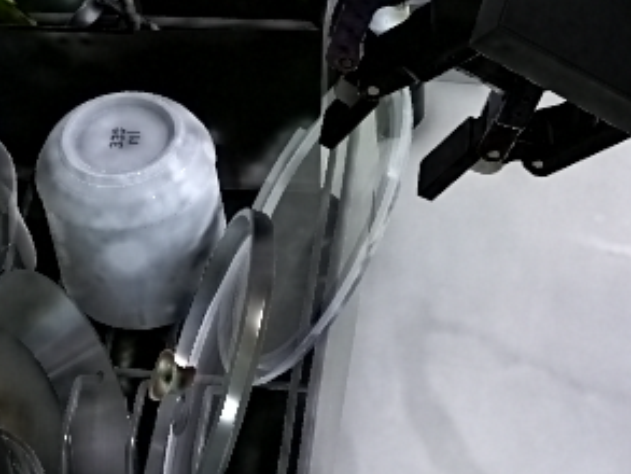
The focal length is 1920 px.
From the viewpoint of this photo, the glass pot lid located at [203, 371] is 31.3 in away.
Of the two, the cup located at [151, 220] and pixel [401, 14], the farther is pixel [401, 14].
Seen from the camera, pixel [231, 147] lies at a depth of 37.2 in.
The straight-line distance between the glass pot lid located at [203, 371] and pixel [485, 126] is 6.1 in.
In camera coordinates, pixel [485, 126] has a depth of 31.6 in.
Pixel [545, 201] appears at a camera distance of 40.2 in.
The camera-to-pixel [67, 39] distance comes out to 35.6 in.
